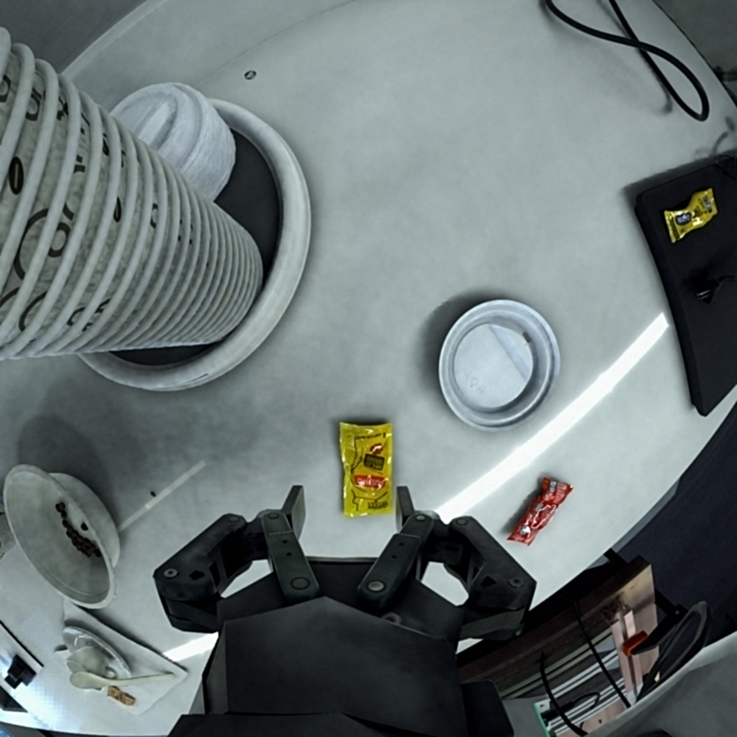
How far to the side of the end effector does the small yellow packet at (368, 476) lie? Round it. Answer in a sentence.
Measured sideways from the fingers, the position of the small yellow packet at (368, 476) is 1 cm right.

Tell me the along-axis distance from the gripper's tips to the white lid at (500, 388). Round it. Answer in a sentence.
Only counting the approach direction, the white lid at (500, 388) is forward of the fingertip plane by 6 cm.

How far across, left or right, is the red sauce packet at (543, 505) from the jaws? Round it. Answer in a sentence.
I need to move sideways to line up with the red sauce packet at (543, 505), and the move is 16 cm right.

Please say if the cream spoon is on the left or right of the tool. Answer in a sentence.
With the gripper as reference, the cream spoon sits to the left.

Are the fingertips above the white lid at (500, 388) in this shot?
No.

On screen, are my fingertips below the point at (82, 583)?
No.

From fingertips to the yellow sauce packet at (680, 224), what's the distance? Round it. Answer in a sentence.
Measured from the fingertips, the yellow sauce packet at (680, 224) is 36 cm away.

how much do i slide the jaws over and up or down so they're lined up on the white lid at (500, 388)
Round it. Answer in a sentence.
To point right at the white lid at (500, 388), I need to shift 11 cm right and 6 cm up.

